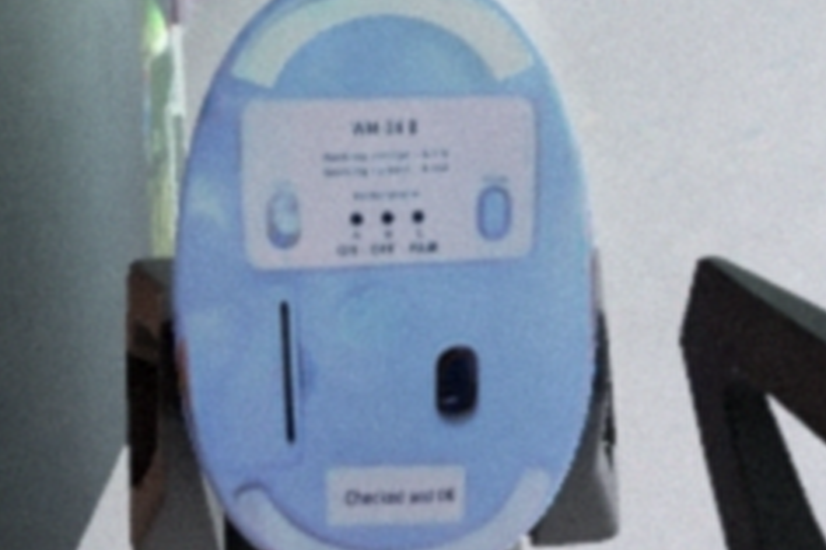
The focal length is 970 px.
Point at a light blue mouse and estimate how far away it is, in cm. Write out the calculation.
Position in the image: (337, 282)
Edge pixels: (171, 275), (595, 275)
Span in pixels = 595 - 171 = 424 px
Real span ≈ 6.0 cm
Distance from the camera = focal length × real span / span in pixels = 970 × 6.0 / 424 = 13.7 cm
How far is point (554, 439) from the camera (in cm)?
14.0
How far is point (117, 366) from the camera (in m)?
0.521
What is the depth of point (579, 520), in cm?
19.0
